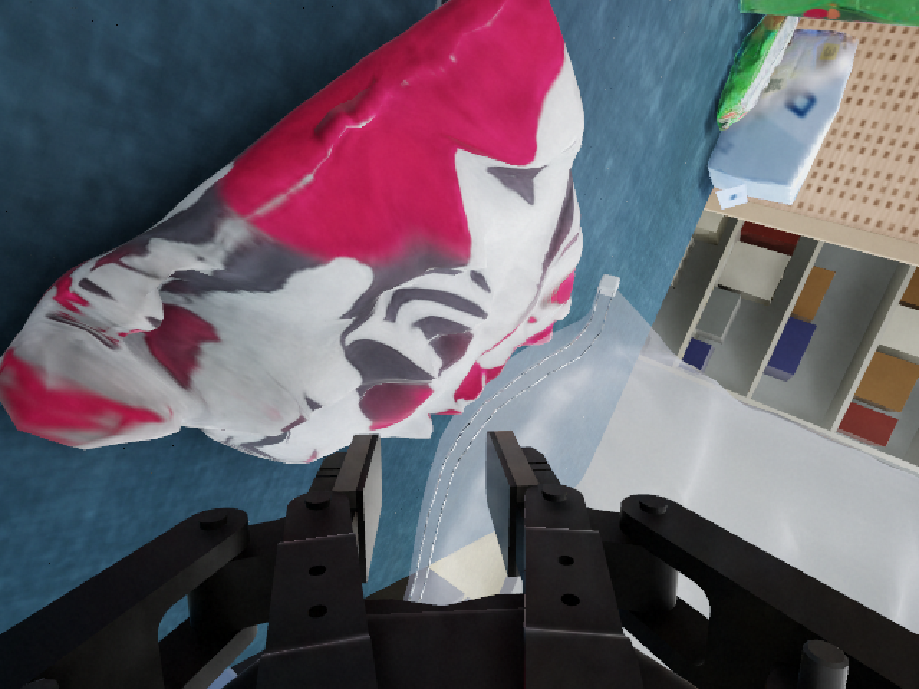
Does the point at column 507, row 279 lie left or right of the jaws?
right
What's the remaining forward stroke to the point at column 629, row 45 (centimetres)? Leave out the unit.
28.5
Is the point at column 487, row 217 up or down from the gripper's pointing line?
up
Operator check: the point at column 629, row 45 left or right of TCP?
right
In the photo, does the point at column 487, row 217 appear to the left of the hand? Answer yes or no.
No.
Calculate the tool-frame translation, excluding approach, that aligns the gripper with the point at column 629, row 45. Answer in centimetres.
14.9 right, 19.6 up
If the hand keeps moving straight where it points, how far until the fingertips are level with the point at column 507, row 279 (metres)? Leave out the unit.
0.084
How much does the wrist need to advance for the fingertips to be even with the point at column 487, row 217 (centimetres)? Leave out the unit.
5.4
